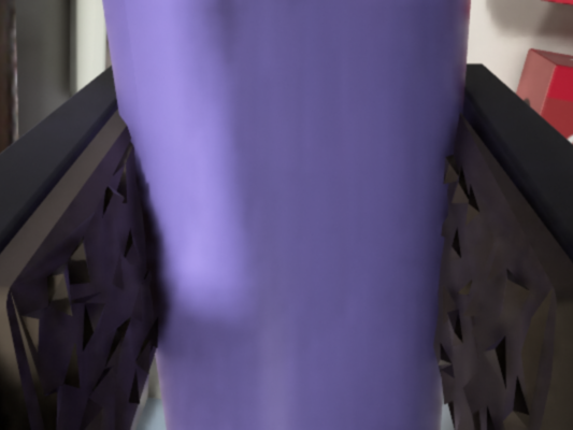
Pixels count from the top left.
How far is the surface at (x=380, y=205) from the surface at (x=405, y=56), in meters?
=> 0.012 m
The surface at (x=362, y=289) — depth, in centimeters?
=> 6.0 cm
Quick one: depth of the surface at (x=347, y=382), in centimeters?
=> 6.4 cm
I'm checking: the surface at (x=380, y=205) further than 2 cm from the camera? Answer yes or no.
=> yes
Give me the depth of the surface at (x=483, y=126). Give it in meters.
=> 0.060 m
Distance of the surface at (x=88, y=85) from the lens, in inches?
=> 2.8 in
